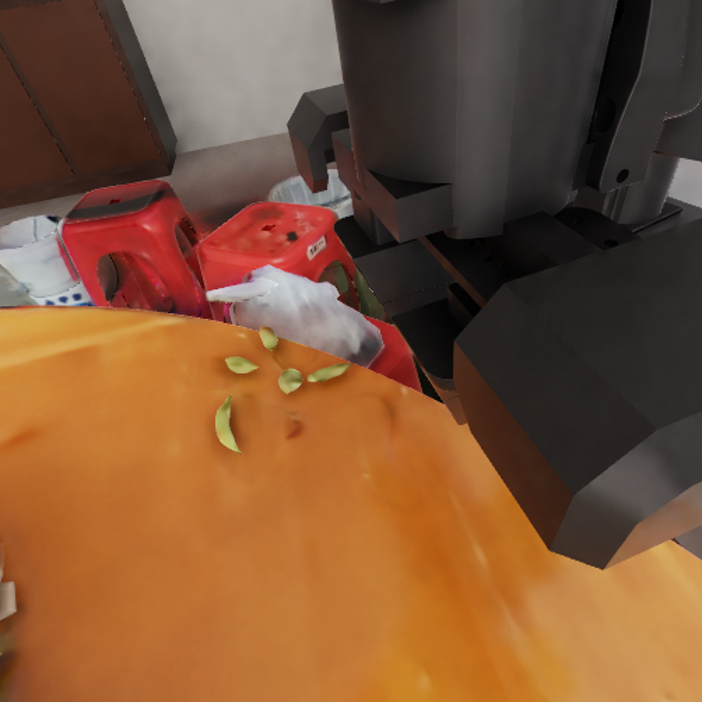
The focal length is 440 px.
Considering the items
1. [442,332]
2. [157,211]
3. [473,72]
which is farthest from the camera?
[157,211]

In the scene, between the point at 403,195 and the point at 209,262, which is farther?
the point at 209,262

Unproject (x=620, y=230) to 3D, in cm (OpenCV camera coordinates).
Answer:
(6.3, -2.8, 10.3)

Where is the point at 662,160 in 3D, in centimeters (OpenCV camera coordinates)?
(20.6, -12.5, 29.0)

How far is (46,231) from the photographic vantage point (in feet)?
5.375

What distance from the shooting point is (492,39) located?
0.077 meters

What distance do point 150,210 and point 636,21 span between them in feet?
4.607

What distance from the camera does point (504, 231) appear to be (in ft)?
0.328

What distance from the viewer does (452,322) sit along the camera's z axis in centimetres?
11.6

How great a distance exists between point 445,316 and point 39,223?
1917 mm

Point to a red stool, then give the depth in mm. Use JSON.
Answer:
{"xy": [148, 214], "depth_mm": 1294}

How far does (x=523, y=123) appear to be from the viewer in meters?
0.086

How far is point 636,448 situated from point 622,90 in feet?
0.254

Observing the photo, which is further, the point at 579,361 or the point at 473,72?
the point at 473,72

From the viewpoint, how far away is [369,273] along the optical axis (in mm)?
150

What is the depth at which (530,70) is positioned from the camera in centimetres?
8.0

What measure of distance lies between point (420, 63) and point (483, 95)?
1.3 centimetres

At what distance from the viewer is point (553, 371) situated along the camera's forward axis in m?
0.062
